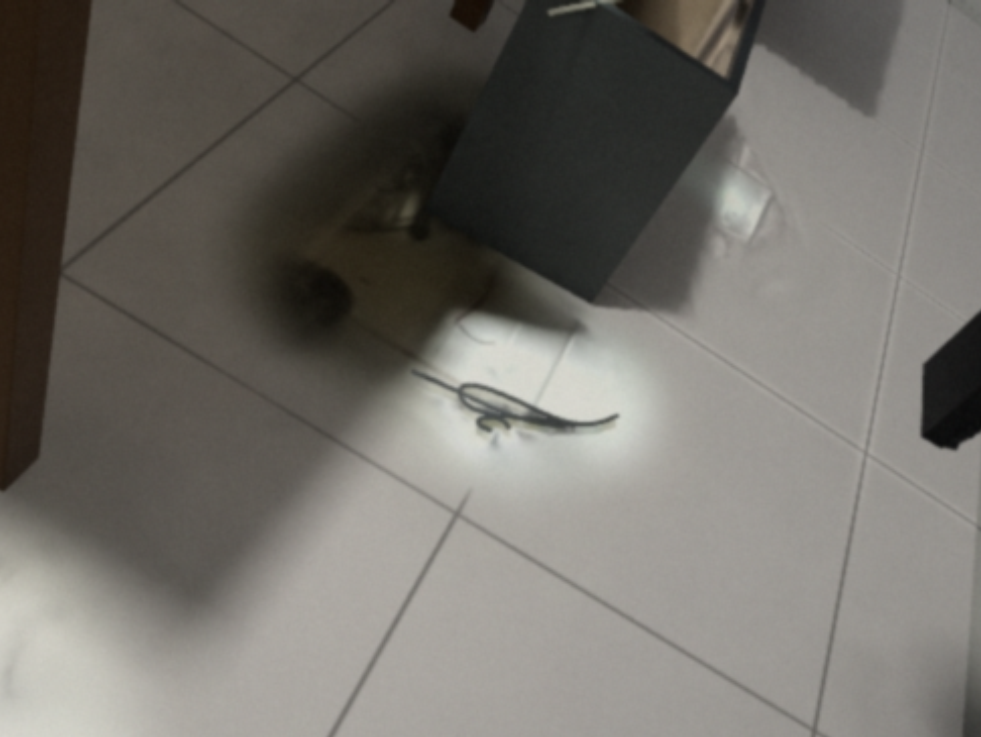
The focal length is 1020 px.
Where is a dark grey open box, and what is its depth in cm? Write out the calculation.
Location: (582, 172)
Endpoints: (500, 52), (692, 160)
Size in pixels = √((692 - 500)² + (160 - 52)²) = 220 px
Physical size ≈ 21.1 cm
Depth = focal length · physical size / size in pixels = 1020 · 21.1 / 220 = 97.8 cm
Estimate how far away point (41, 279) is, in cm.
60.5
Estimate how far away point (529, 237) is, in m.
1.12
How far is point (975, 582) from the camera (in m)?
1.22
